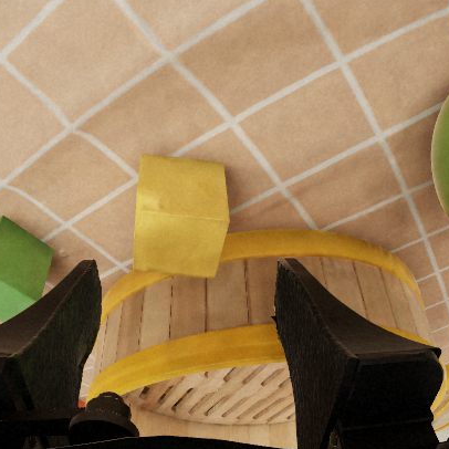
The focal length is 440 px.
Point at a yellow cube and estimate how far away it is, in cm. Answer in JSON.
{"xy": [170, 244], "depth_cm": 16.5}
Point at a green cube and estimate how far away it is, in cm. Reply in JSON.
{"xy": [6, 263], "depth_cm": 19.1}
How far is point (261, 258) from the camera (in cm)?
20.0
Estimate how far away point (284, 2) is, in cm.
12.1
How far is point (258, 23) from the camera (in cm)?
12.8
